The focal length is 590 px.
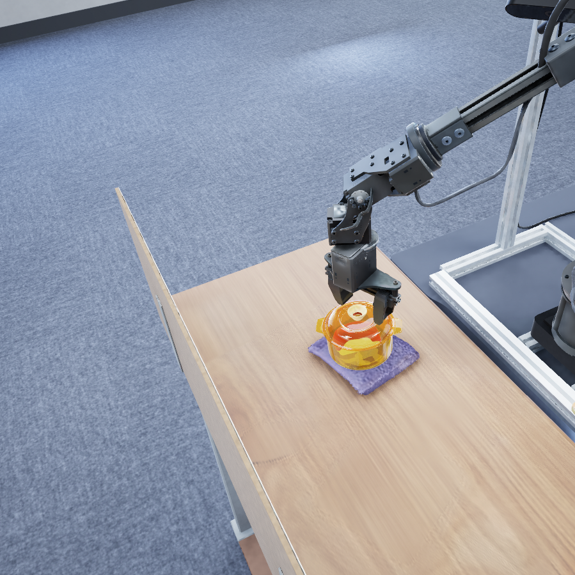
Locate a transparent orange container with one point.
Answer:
(380,353)

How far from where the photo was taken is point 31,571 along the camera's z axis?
1.317m

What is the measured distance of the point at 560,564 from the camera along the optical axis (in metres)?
0.546

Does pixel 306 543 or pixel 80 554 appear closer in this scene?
pixel 306 543

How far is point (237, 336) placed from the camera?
0.804m

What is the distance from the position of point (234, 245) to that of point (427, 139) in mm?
1631

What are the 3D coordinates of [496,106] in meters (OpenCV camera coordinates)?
(0.187, -0.162, 0.524)

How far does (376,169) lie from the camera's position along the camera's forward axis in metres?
0.553

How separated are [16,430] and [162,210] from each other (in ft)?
3.421

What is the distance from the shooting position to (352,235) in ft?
1.985

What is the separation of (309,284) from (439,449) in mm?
317

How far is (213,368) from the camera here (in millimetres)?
765

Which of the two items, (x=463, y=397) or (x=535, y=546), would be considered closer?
(x=535, y=546)

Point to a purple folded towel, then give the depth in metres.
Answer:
(368, 382), 0.705 metres

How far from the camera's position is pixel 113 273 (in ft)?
6.823

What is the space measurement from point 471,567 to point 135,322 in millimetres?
1491

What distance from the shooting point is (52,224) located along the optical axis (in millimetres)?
2347

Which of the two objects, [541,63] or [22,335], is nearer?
[541,63]

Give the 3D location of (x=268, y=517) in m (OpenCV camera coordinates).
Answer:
(-0.014, 0.163, 0.420)
